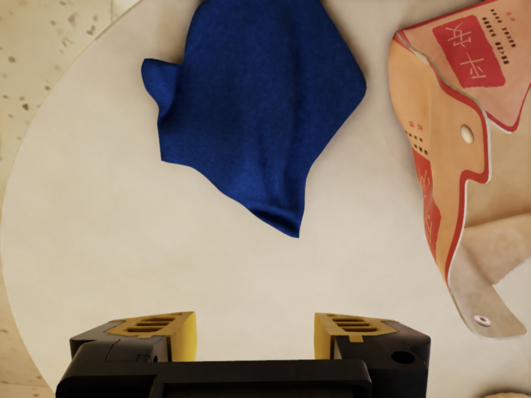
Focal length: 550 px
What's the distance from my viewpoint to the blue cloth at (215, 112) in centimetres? 38.4
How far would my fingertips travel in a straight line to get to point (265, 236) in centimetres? 27.5
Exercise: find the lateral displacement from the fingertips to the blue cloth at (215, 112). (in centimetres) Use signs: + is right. -3.1
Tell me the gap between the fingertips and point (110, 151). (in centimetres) 27.4
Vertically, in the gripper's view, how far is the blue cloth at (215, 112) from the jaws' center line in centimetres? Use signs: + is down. -6.3
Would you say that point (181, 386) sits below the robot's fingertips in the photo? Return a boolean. True
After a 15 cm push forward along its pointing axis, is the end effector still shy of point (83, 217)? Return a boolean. True
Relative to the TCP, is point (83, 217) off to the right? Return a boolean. False
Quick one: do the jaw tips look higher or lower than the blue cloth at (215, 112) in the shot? Lower
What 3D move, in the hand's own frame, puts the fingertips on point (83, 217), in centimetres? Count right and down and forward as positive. [-15.3, 3.4, 26.4]
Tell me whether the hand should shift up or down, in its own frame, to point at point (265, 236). down
